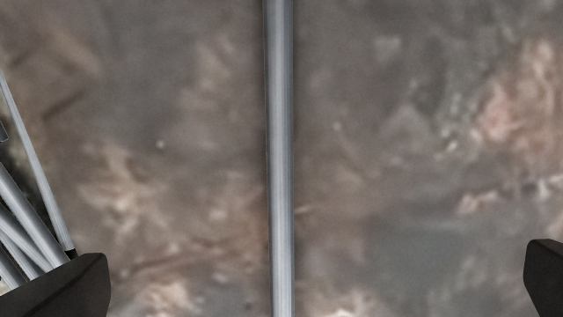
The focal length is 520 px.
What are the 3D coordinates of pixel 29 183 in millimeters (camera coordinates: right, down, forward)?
(-88, 9, 184)

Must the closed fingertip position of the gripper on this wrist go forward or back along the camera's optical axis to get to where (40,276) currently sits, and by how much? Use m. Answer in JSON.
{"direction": "back", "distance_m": 0.018}

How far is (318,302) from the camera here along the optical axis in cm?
13.3

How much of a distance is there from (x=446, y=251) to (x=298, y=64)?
59 millimetres

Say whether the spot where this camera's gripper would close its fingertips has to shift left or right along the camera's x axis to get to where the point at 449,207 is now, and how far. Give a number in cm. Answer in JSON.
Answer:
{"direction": "right", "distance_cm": 3.3}

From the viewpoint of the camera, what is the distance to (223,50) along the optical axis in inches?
4.43

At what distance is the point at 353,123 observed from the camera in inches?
4.66

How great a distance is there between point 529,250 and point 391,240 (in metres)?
0.03

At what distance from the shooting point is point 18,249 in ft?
0.61

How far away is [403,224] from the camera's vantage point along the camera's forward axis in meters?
0.13

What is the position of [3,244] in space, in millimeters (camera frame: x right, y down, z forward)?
(-102, 31, 191)

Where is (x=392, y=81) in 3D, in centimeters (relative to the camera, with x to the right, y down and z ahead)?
(2.5, -1.7, 11.5)

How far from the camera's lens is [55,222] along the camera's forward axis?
18.2cm

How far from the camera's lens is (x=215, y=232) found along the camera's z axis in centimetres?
12.6

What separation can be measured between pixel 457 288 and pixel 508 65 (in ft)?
0.18

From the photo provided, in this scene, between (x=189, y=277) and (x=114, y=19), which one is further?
(x=189, y=277)

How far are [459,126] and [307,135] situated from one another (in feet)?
0.11

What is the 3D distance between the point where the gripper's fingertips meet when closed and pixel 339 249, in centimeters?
2.0

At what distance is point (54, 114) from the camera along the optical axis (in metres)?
0.12

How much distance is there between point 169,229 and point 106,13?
51 mm

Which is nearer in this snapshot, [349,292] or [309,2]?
[309,2]

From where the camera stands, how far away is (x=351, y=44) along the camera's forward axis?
0.11m

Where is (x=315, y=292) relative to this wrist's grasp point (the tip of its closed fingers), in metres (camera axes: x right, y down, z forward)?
(0.001, 0.010, 0.022)

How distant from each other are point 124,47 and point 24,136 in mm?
81
